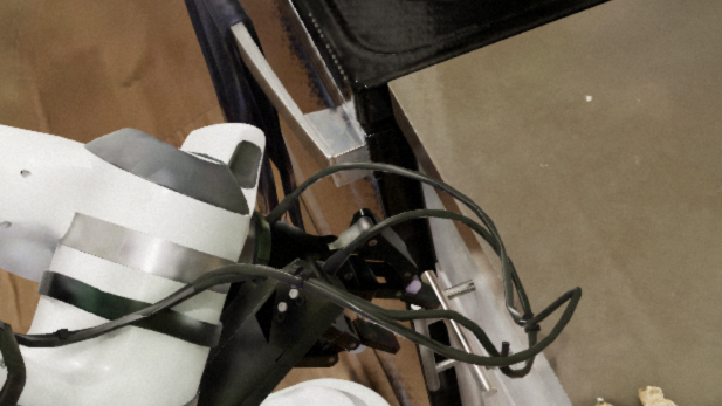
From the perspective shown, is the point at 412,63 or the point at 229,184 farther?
the point at 412,63

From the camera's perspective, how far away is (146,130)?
7.933ft

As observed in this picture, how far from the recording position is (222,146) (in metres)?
0.826

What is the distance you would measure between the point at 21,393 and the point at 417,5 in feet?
1.855

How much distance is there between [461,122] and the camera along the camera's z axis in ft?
3.170

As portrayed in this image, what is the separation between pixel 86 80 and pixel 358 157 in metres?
1.588

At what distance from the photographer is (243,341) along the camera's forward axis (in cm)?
79.2

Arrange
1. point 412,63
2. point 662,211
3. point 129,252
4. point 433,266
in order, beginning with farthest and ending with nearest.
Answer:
point 433,266 → point 412,63 → point 662,211 → point 129,252

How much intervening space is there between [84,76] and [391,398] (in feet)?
3.756

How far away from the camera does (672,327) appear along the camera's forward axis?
2.653 feet

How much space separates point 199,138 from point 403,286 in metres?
0.178

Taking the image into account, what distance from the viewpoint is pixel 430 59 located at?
1017 millimetres

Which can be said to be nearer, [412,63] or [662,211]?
[662,211]

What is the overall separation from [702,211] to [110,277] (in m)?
0.413

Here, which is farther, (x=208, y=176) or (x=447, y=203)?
(x=447, y=203)

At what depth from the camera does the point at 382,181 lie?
1088mm

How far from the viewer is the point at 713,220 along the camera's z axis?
2.827 feet

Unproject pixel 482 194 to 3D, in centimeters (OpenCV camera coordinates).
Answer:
(8.6, -0.6, 91.3)

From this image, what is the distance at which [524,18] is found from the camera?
40.59 inches

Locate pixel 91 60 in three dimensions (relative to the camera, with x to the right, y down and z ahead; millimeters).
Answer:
(-536, -284, 2590)

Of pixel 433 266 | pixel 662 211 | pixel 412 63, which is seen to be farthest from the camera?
pixel 433 266

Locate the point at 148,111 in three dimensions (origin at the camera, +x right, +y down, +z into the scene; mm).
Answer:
(-402, -172, 2454)

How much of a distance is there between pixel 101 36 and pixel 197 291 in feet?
6.761
